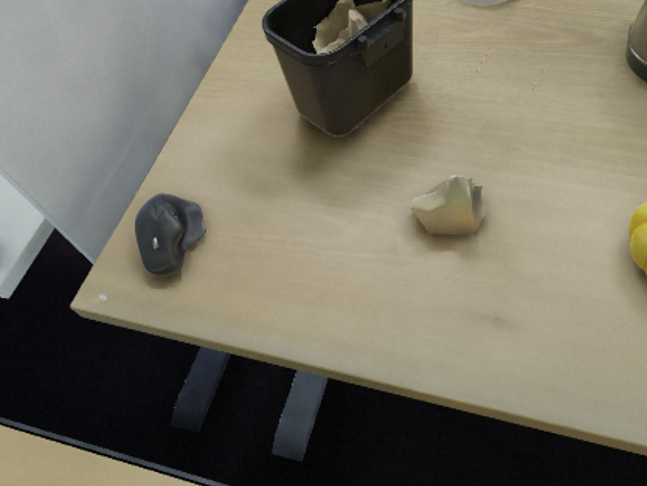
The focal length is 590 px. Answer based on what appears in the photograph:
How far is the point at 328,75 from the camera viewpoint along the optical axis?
2.335ft

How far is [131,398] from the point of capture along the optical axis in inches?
62.69

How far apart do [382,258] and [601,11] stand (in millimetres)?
541

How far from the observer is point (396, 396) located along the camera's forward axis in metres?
1.46

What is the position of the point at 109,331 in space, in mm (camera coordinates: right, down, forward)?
(-586, 242, 1708)

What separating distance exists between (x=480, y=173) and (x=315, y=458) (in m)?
0.92

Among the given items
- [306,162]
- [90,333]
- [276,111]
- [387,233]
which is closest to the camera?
[387,233]

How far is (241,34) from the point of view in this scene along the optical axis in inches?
38.79

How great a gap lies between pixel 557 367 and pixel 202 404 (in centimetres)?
107.3

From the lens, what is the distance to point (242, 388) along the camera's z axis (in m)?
1.55

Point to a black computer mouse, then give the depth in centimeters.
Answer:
(172, 238), 74.1 centimeters

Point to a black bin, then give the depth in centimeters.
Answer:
[371, 72], 76.1 centimeters

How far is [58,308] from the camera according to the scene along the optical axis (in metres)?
1.78

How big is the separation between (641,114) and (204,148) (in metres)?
0.61

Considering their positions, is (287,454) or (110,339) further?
(110,339)

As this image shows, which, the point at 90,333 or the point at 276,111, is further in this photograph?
the point at 90,333

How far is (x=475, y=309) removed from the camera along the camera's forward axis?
0.66m

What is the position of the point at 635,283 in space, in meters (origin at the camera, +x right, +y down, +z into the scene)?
(0.350, 0.046, 0.641)

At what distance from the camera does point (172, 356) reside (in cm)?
163.1

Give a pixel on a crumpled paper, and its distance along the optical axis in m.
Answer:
(467, 211), 0.687 m
